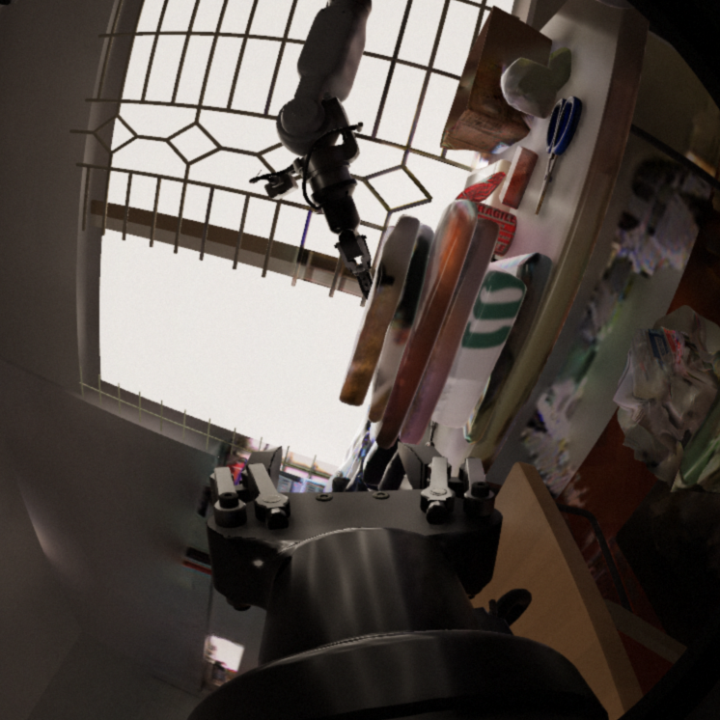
[INFO] estimated depth of the flat package @ (420, 348): 43.3 cm
[INFO] distance from camera to the reddish-brown block @ (523, 168): 53.7 cm
[INFO] point (450, 504) distance to camera: 12.1 cm
[INFO] the white packet @ (422, 247) z distance from camera: 43.4 cm
[INFO] point (264, 472) depth: 14.4 cm
[INFO] point (521, 184) camera range: 55.3 cm
